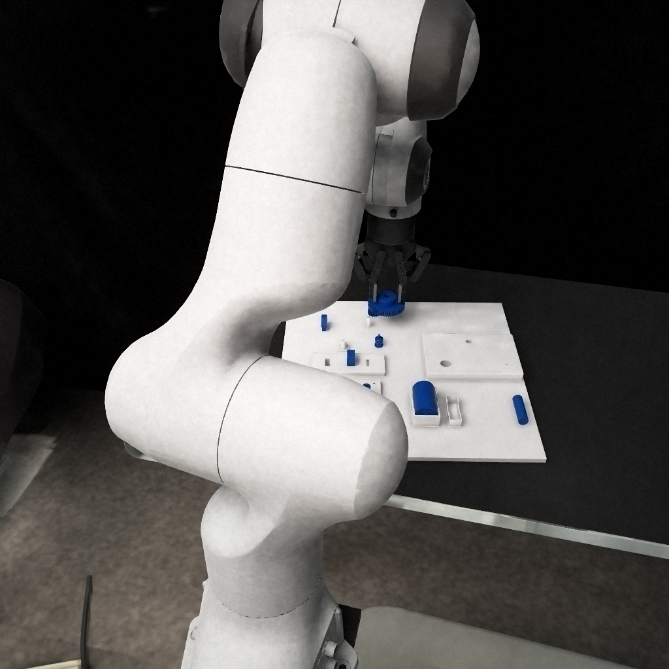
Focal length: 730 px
distance the large blue gear seen at 383,300 to the spot at pixel 441,65	677 mm
measured distance the thick blue cylinder seen at 423,388 to the spot at pixel 352,307	279 mm
the large blue gear seen at 383,300 vs the spot at pixel 100,440 farther	the spot at pixel 100,440
camera-to-thick blue cylinder seen at 423,388 distance	1081 mm
the spot at pixel 72,609 camera range	1702 mm
depth to the spot at pixel 347,257	545 mm
